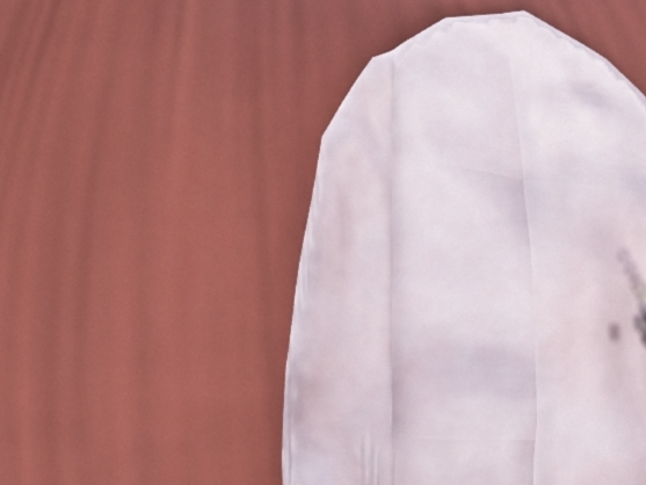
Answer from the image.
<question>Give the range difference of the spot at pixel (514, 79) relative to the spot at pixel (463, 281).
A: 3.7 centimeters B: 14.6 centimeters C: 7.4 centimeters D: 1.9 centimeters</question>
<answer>A</answer>
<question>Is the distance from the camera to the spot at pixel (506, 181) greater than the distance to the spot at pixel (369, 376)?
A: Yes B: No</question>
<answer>A</answer>
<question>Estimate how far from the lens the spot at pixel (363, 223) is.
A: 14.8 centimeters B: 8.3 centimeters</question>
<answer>A</answer>
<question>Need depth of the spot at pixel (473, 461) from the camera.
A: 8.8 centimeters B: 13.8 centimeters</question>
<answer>B</answer>
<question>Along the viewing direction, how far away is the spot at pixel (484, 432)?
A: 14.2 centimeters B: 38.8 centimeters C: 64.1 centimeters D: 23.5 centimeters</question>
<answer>A</answer>
